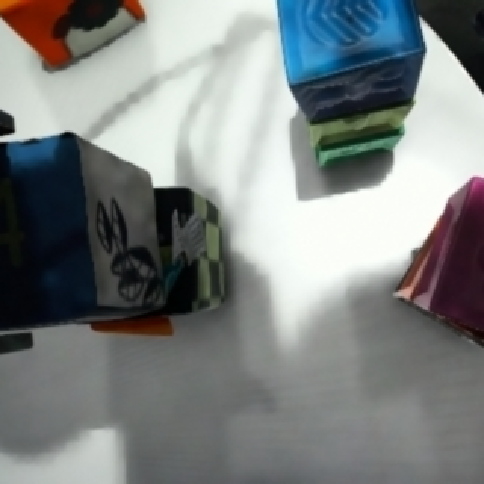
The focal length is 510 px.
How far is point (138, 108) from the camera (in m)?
0.383
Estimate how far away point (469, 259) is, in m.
0.190
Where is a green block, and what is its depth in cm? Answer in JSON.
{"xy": [344, 150], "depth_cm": 33.6}
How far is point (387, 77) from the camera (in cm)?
22.0
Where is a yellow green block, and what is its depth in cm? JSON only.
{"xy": [401, 109], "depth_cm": 26.7}
